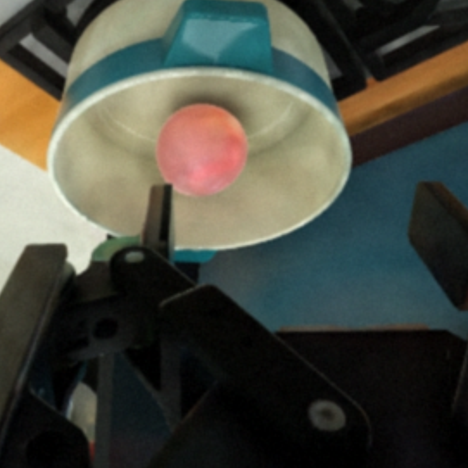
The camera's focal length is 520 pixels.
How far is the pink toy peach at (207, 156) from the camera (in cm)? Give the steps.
Physical size ≈ 4.3 cm
Opposite edges: (169, 118), (232, 181)
Apparent size = √((232 − 169)² + (181 − 118)²) = 89 px
Depth = focal length × physical size ÷ apparent size = 520 × 4.3 ÷ 89 = 25.1 cm
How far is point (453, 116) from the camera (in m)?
0.304
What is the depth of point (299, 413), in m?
0.075
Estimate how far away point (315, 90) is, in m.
0.185
